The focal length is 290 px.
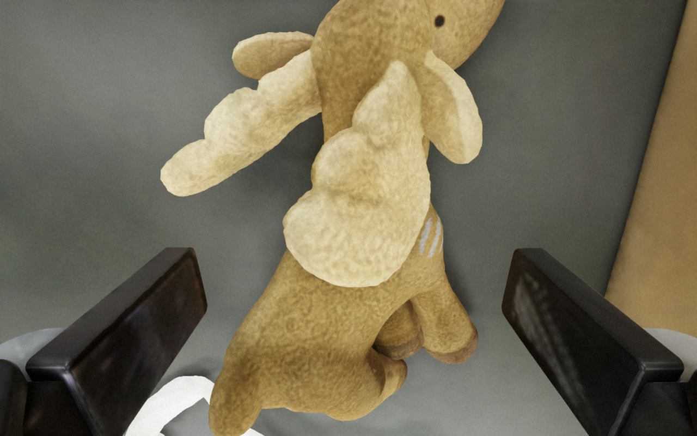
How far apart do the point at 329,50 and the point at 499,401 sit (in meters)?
0.25

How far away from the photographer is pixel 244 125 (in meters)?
0.08

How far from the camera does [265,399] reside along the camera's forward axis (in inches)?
4.01

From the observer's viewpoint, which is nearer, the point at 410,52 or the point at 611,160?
the point at 410,52

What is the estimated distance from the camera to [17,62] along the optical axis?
0.13 metres

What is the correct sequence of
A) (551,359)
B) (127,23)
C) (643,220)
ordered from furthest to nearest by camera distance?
(643,220)
(127,23)
(551,359)

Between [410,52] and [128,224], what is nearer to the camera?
[410,52]

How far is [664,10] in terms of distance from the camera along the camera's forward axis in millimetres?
121

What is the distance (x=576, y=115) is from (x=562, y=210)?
0.05m

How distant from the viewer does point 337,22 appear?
3.09 inches

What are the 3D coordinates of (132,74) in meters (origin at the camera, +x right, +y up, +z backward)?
(-0.097, 0.065, -0.133)

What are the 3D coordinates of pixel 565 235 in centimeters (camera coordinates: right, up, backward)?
(11.9, -0.9, -16.1)

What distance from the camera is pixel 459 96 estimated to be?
7.7 cm

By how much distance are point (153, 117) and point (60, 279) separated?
0.400ft

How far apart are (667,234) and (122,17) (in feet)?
0.85

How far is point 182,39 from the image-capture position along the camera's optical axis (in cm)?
12.7

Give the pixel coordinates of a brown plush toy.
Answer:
(373, 68)

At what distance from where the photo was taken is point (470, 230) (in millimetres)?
160
